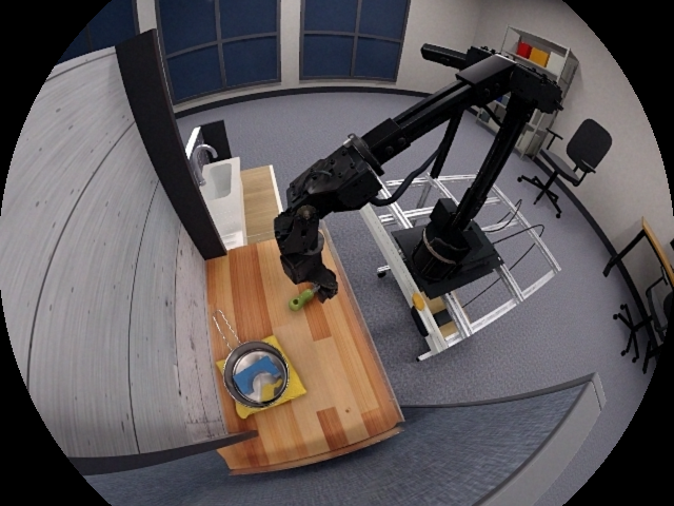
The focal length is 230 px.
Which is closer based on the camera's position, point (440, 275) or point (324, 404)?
point (324, 404)

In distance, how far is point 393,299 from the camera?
106.2 centimetres

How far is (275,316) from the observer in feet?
1.219

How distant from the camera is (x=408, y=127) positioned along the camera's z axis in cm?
16.9

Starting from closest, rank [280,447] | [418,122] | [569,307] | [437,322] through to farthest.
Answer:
1. [418,122]
2. [280,447]
3. [437,322]
4. [569,307]

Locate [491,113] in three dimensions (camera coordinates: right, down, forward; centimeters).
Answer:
(15.1, -13.7, 16.5)

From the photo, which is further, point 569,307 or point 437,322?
point 569,307

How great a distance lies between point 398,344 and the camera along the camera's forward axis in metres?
0.936

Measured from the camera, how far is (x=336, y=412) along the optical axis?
28.8 cm

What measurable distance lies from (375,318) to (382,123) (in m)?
0.925

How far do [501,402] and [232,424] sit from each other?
0.397 m

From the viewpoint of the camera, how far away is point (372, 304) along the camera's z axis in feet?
3.423

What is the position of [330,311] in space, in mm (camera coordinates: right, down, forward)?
(-12, 99, 385)

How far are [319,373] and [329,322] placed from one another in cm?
8.8

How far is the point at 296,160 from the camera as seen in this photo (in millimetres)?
1679

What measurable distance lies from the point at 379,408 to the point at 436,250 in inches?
10.52

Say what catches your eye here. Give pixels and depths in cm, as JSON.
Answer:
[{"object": "silver metal pan", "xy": [261, 348], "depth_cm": 32.7}, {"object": "blue arch block", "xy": [246, 383], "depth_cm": 26.9}]

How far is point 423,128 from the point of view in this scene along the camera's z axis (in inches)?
6.84
